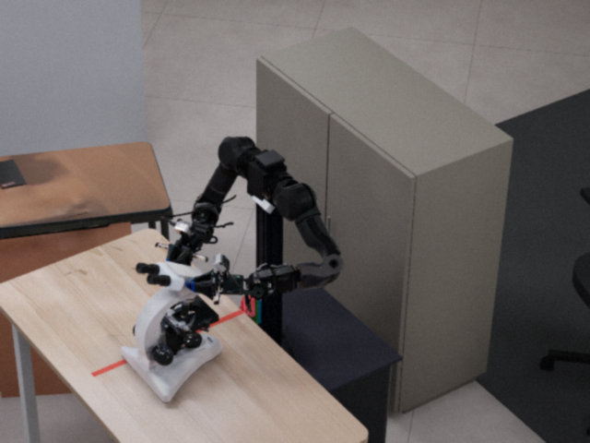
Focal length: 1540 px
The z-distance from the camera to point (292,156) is 5.43 m.
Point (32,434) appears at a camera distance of 5.11 m.
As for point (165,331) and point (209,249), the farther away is point (209,249).
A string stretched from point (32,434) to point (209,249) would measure 1.39 m.
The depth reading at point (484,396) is 5.57 m.
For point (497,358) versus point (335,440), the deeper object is point (497,358).
